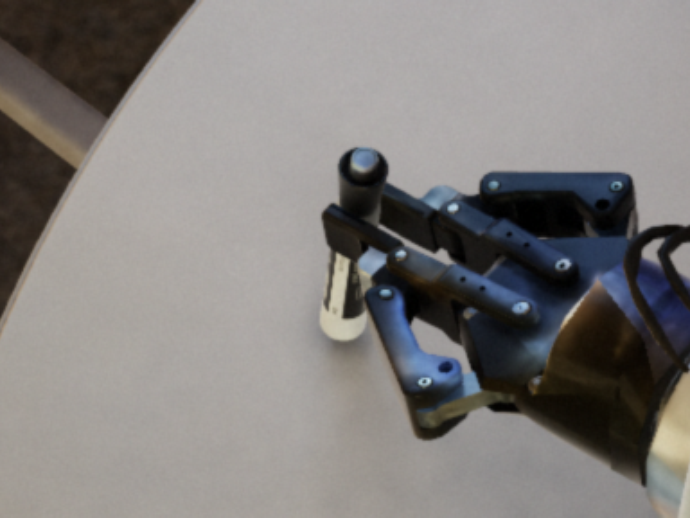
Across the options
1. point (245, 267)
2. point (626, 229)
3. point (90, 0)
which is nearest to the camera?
point (626, 229)

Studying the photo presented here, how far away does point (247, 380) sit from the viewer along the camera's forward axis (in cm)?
146.2

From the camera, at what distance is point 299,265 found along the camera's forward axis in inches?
58.66

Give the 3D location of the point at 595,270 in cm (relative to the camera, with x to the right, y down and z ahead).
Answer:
(9.2, 0.4, 134.7)

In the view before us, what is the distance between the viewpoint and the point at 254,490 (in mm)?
1438

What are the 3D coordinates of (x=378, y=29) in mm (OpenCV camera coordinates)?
(14, -97, 1550)

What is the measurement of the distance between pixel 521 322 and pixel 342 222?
93 millimetres

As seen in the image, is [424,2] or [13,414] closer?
[13,414]

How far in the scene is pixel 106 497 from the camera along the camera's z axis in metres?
1.432

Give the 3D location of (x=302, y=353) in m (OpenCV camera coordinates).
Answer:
(-0.017, 0.038, 1.470)

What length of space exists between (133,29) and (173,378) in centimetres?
96.1

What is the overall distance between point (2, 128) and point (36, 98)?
11.4 cm

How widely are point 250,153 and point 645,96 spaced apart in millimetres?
170

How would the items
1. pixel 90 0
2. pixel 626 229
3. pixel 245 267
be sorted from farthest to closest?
pixel 90 0 → pixel 245 267 → pixel 626 229

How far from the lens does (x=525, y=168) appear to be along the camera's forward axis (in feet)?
4.988

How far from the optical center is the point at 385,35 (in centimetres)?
154.9

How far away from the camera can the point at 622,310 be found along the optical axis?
129.8 cm

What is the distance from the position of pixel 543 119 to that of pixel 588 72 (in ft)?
0.102

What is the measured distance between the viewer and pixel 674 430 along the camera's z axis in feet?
4.159

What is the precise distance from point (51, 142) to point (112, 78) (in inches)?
5.61

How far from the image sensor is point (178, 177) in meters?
1.507

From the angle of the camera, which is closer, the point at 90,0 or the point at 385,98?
the point at 385,98

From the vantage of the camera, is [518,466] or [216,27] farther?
[216,27]
